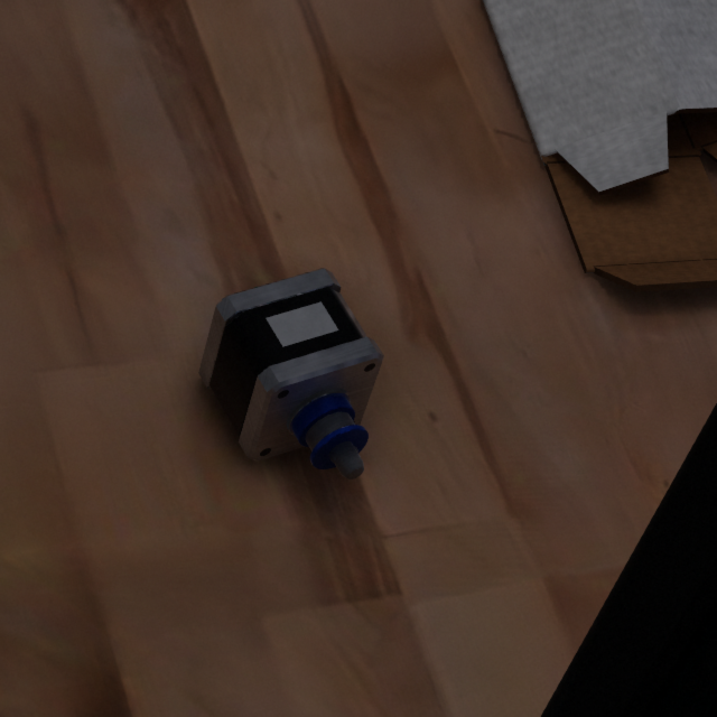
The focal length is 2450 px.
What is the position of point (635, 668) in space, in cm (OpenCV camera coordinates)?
(1.6, 1.8, 14.2)

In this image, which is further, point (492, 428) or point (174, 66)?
point (174, 66)

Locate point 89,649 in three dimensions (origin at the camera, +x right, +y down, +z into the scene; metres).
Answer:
(-0.080, 0.086, 0.727)

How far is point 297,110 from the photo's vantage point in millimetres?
880

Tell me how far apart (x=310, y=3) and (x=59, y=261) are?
6.43 inches

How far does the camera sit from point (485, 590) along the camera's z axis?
769 millimetres

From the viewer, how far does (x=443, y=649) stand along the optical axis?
29.63 inches

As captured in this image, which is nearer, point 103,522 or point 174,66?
point 103,522

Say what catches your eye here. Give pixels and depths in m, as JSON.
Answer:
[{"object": "shaft fitting", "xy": [326, 416], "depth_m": 0.761}, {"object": "motor", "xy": [306, 342], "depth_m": 0.760}]

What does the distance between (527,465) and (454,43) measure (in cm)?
19.2

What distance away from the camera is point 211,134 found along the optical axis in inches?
33.99

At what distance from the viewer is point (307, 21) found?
0.91m

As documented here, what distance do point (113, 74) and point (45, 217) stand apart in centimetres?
7.4

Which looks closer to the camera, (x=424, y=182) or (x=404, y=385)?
(x=404, y=385)

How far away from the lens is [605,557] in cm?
78.7

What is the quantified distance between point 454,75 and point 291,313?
177 millimetres

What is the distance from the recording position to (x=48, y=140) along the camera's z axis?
33.31 inches

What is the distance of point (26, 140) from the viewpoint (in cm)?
84.4
